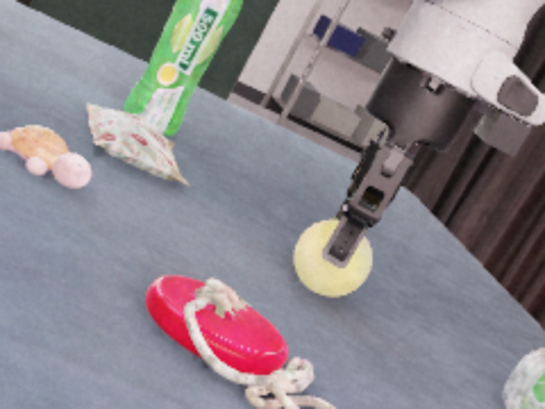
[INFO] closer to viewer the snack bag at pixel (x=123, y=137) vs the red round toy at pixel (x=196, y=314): the red round toy
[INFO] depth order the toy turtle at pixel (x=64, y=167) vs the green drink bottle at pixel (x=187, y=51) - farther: the green drink bottle
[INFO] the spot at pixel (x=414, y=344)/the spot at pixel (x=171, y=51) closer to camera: the spot at pixel (x=414, y=344)
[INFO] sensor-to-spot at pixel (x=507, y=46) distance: 88.5 cm
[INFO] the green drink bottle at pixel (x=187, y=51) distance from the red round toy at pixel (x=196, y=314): 53.6 cm
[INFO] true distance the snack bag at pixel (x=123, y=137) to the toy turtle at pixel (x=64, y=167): 18.0 cm
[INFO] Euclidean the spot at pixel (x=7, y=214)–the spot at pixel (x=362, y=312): 35.0 cm
